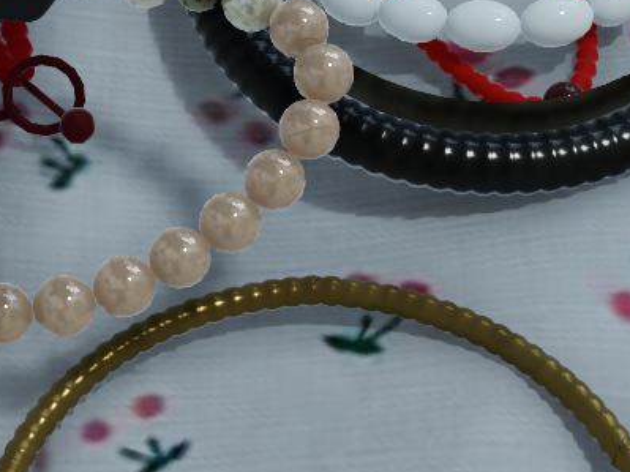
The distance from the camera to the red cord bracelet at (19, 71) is 0.229 metres.
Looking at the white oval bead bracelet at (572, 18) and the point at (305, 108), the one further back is the white oval bead bracelet at (572, 18).
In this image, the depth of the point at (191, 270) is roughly 0.196 metres.
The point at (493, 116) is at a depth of 0.227 metres.
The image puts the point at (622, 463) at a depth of 0.197 metres.
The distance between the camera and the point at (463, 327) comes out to 0.210 metres.
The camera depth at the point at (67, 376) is 0.209 metres.
